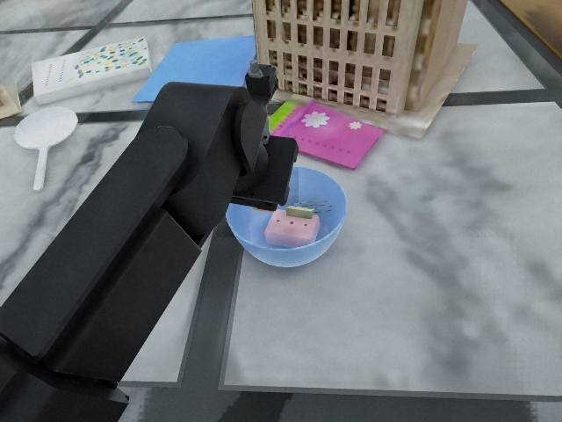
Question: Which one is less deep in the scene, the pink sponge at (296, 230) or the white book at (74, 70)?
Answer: the pink sponge

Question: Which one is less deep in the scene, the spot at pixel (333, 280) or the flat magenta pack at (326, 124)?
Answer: the spot at pixel (333, 280)

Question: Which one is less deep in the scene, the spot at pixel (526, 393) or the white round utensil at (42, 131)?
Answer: the spot at pixel (526, 393)

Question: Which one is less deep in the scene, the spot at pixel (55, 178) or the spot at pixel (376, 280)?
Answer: the spot at pixel (376, 280)

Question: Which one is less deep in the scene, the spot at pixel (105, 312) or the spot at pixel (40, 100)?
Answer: the spot at pixel (105, 312)

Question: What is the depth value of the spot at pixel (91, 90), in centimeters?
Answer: ~90.8 cm

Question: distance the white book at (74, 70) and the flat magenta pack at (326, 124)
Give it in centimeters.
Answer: ~66.0 cm

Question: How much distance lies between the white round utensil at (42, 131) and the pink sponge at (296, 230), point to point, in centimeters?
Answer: ~59.6 cm

